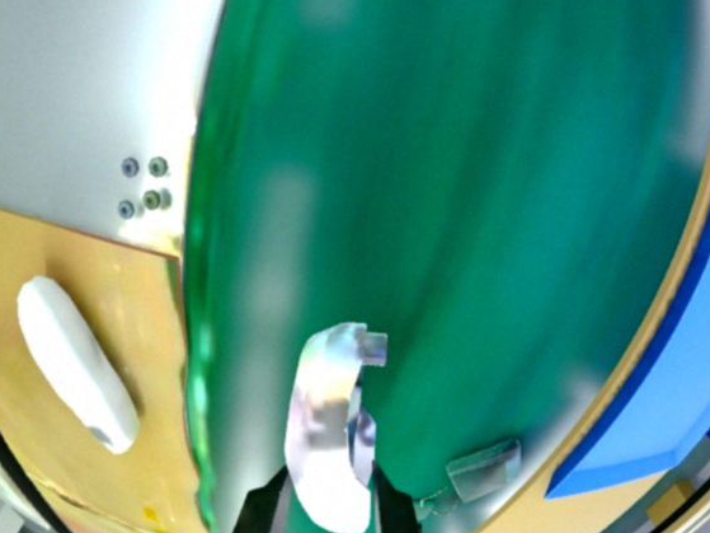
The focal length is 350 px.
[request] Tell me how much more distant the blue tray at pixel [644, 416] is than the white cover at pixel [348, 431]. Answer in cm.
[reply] The blue tray at pixel [644, 416] is 12.8 cm farther back.
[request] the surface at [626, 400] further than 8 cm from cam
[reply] yes
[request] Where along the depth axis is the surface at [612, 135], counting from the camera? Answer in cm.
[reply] Approximately 14.6 cm.
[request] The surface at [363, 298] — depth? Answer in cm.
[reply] The depth is 18.1 cm.
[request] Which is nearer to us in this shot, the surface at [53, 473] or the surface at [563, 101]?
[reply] The surface at [563, 101], by the look of it.
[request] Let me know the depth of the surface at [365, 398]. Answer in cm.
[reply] That's 21.0 cm.
